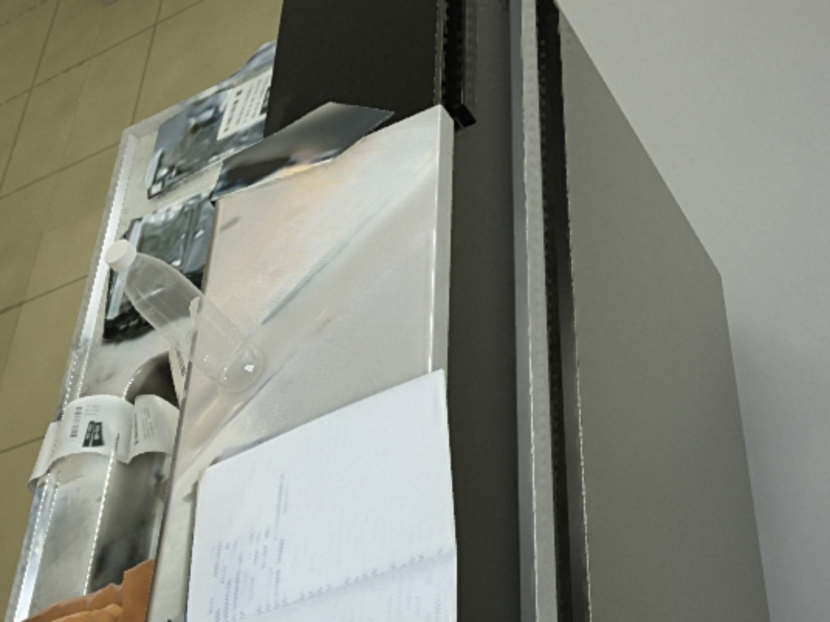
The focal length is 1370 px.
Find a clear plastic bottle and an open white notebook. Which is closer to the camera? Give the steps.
Clear plastic bottle: at (155, 285), depth ≈ 135.9 cm
Open white notebook: at (375, 560), depth ≈ 121.5 cm
Compare the depths: 121.5 < 135.9
Answer: open white notebook
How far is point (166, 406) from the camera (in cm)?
195.9
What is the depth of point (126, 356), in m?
2.052
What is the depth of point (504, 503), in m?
1.436
